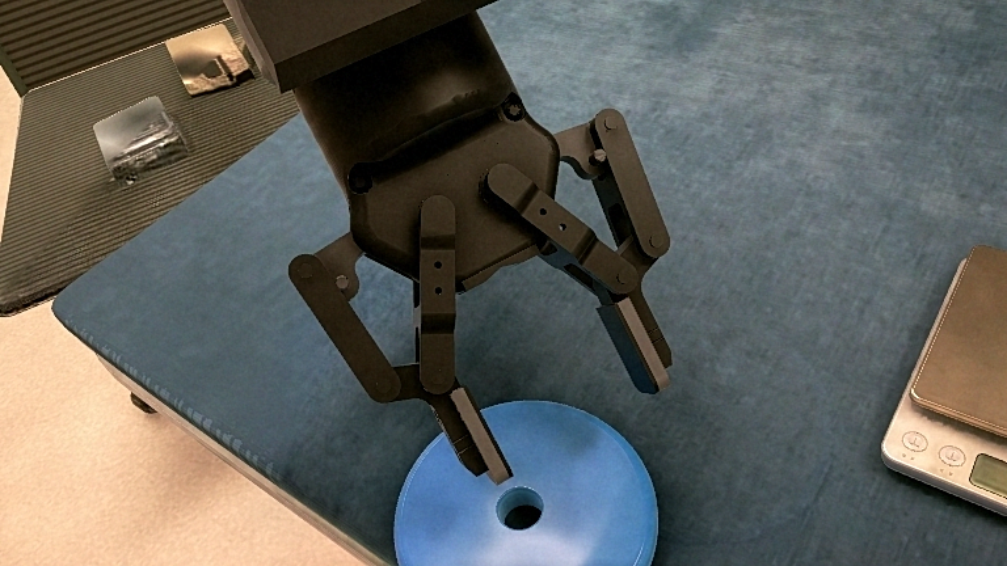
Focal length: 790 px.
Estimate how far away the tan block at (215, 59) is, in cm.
119.7
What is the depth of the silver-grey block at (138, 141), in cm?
101.0
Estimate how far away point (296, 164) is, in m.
0.543
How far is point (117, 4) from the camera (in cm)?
130.1
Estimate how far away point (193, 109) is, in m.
1.171
